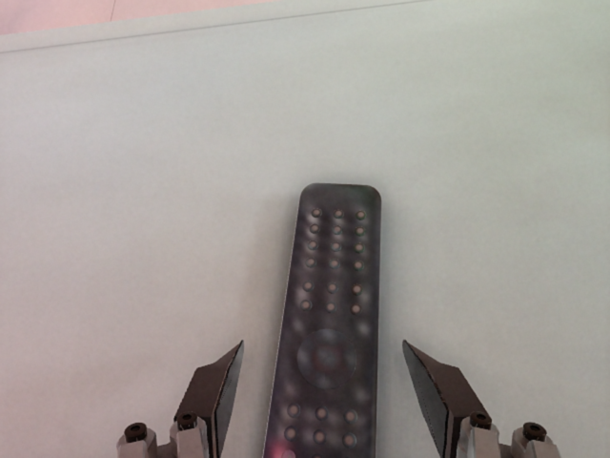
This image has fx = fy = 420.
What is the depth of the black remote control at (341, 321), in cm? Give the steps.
Real size ≈ 4.6 cm
Endpoints: (282, 320), (379, 322)
Size in the image = sqrt((379 - 282)^2 + (322 - 320)^2) = 97 px
Depth = focal length * real size / size in the image = 420 * 4.6 / 97 = 19.9 cm
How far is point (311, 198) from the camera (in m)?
0.23
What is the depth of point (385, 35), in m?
0.33
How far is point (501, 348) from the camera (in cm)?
20.3
